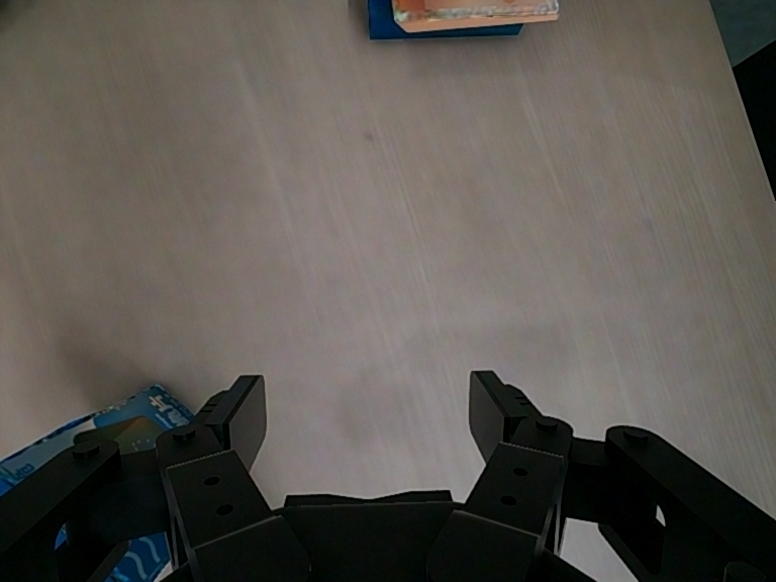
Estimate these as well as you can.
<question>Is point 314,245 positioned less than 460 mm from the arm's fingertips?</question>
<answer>Yep.</answer>
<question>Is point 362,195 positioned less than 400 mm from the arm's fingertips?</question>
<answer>Yep.</answer>
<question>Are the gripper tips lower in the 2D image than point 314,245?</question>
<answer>Yep.</answer>
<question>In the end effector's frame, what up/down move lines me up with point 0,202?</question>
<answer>67 mm up.</answer>
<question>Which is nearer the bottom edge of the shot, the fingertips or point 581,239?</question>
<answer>The fingertips.</answer>
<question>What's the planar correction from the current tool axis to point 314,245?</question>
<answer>37 mm left, then 38 mm up.</answer>
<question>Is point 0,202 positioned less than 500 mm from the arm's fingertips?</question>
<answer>Yep.</answer>
